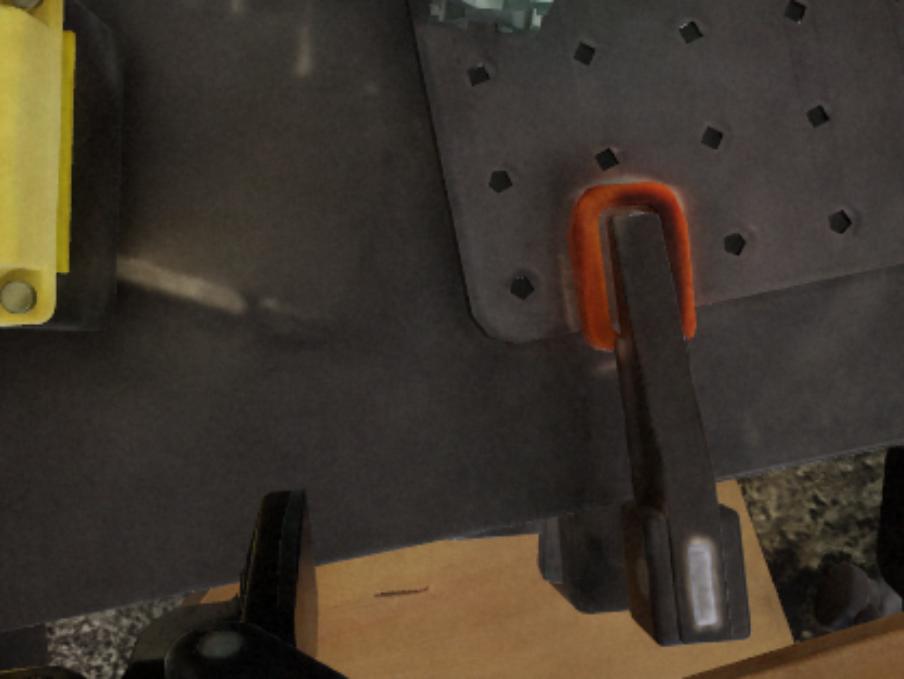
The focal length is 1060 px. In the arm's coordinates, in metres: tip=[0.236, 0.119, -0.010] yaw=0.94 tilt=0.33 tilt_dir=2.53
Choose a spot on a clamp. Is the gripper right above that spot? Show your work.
Clamp: pixel (671, 589)
Going straight down, the gripper lands at: (509, 446)
Offset right in the image ≈ 0.026 m
Offset up in the image ≈ -0.027 m
Image right, in the arm's axes = (cos(yaw), sin(yaw)) = (cos(0.94), sin(0.94)) = (0.590, 0.808)
Image up, in the arm's axes = (-sin(yaw), cos(yaw)) = (-0.808, 0.590)
Move = offset right × image right + offset up × image up = 0.026 × (0.590, 0.808) + (-0.027) × (-0.808, 0.590) = (0.037, 0.005) m
Goal = tip + move = (0.236, 0.119) + (0.037, 0.005) = (0.273, 0.124) m
Distance to move = √(0.037² + 0.005²) = 0.037 m
Lined up (within 0.02 m)? 0.037 ≥ 0.02, so no
